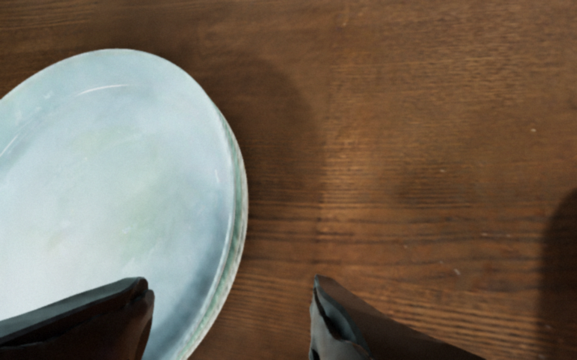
> From the surface at (417,248), how far is the surface at (348,130)?
6.9cm
> From the camera, how far is the surface at (421,99)?
16.1cm
> Which is the more faraway one, the surface at (417,248) or the surface at (348,130)?
the surface at (348,130)
> What's the distance to the surface at (239,311) from the camera position?
15.0cm
> depth from camera for the surface at (334,17)
18.9cm
> How far off is the surface at (503,318) from the surface at (239,311)?
11.6cm
> The surface at (503,318) and the surface at (10,235): which one is nearer to the camera?
the surface at (503,318)
> Distance of the surface at (421,99) relative to the surface at (334,17)?
7.7cm
